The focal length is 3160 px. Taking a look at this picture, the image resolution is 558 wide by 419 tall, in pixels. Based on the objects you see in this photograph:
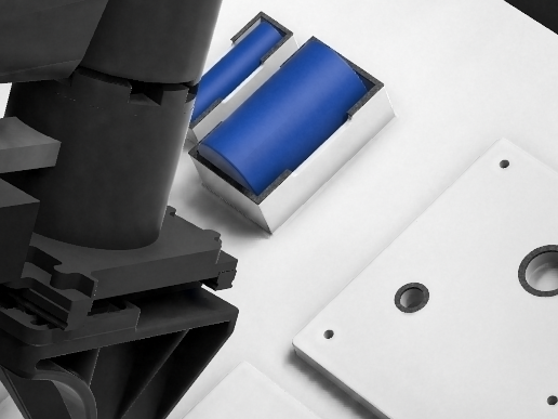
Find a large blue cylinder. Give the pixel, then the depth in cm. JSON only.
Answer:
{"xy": [316, 113], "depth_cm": 114.7}

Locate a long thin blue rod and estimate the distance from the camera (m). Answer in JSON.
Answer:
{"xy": [258, 42], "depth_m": 1.189}

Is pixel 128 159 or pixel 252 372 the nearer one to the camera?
pixel 128 159

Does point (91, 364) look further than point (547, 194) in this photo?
No

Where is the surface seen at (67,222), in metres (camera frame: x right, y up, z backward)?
(-0.065, -0.004, -0.973)

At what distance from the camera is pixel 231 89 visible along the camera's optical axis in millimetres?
1185

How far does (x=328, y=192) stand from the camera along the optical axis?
1159mm

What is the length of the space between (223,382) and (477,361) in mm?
91

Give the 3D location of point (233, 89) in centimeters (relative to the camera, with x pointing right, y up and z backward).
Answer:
(-1.7, 4.5, -118.6)

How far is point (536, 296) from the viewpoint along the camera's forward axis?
109.8 cm

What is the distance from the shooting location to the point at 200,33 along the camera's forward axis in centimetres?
96.6

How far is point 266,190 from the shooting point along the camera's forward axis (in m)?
1.14

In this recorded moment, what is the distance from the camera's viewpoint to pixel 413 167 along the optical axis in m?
1.16

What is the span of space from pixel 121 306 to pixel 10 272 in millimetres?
80

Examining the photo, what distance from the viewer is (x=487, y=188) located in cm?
113.0

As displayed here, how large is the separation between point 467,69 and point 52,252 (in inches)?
10.25

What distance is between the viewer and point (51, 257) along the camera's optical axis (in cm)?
96.1

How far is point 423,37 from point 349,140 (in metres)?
0.06

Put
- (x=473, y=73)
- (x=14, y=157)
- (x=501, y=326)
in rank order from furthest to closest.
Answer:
(x=473, y=73) → (x=501, y=326) → (x=14, y=157)
